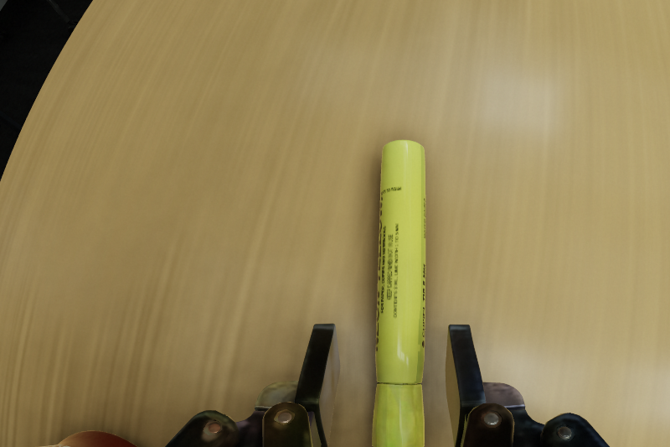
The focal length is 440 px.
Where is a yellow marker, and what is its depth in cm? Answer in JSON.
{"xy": [399, 332], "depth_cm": 14.8}
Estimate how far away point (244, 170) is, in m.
0.187
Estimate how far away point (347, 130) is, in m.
0.191
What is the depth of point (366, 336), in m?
0.166
